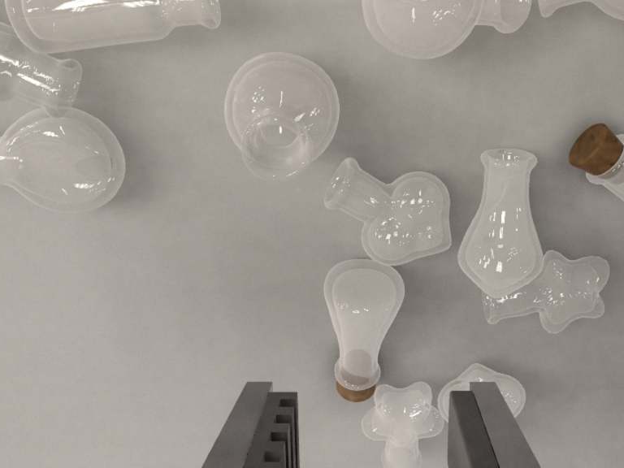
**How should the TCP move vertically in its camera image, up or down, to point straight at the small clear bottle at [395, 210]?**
Head up to aim at the small clear bottle at [395, 210].

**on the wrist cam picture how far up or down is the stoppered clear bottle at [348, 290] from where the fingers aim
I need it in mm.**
Around 9 mm up, I think.

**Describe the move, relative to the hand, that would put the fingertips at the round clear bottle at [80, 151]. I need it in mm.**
Move 47 mm left, 37 mm up and 21 mm forward.

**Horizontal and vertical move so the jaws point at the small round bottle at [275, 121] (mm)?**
Roughly 13 mm left and 42 mm up.

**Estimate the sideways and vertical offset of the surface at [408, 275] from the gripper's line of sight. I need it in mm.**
About 8 mm right and 8 mm up.

